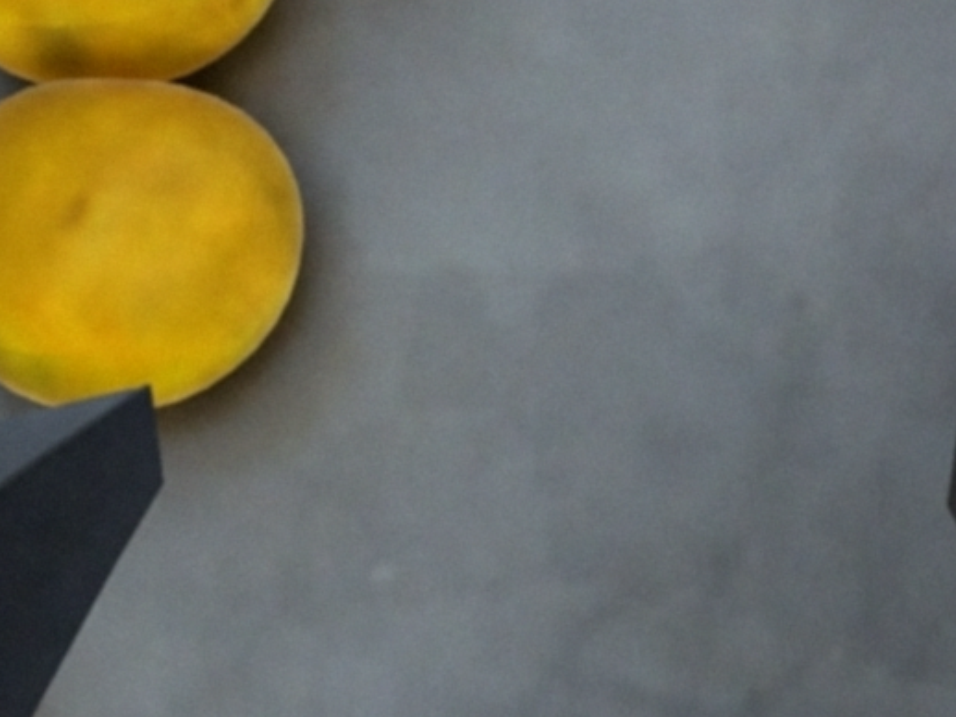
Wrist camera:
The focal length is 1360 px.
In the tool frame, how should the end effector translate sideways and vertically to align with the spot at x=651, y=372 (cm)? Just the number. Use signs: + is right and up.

(2, -6)

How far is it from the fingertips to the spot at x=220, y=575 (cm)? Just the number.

14

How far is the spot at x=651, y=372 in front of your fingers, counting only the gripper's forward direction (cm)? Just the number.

12

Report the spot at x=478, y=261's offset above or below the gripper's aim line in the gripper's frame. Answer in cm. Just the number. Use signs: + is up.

-5

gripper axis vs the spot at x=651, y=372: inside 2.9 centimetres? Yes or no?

no

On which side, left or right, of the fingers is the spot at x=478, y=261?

left

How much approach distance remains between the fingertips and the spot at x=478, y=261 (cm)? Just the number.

14

